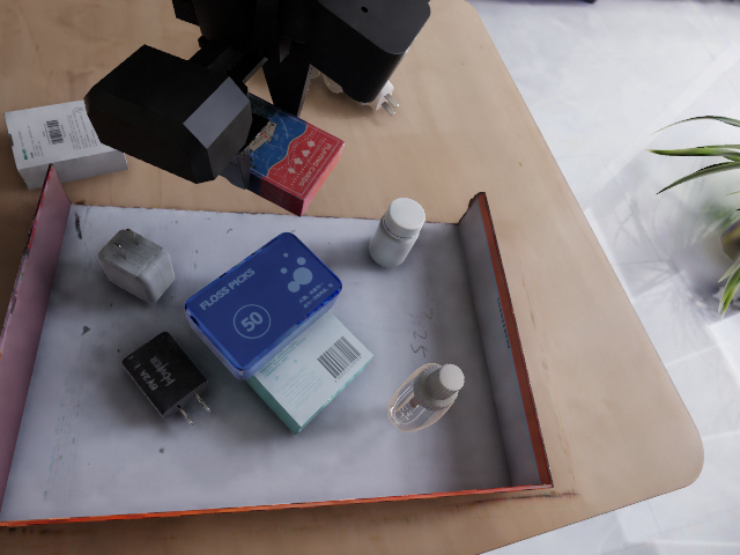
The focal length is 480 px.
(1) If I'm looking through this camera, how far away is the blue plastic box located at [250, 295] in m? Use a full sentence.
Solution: Judging by eye, the blue plastic box located at [250, 295] is 0.303 metres from the camera.
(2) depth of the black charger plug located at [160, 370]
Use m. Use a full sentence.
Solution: Along the camera's viewing axis, the black charger plug located at [160, 370] is 0.305 metres out.
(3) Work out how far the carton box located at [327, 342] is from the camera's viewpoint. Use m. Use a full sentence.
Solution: Measured from the camera, the carton box located at [327, 342] is 0.330 metres away.
